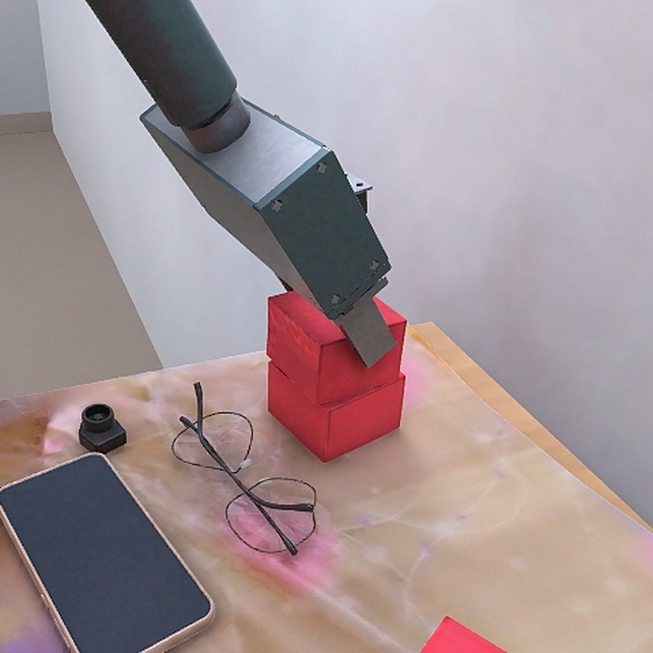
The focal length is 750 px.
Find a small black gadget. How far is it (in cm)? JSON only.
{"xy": [95, 423], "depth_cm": 49.6}
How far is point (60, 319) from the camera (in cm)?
205.0
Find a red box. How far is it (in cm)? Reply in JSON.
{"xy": [384, 400], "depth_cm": 50.3}
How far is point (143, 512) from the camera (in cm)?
44.5
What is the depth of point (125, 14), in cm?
32.2
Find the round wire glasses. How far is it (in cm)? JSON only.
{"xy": [261, 521], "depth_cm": 44.6}
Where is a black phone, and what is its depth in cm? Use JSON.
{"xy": [117, 565], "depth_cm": 41.1}
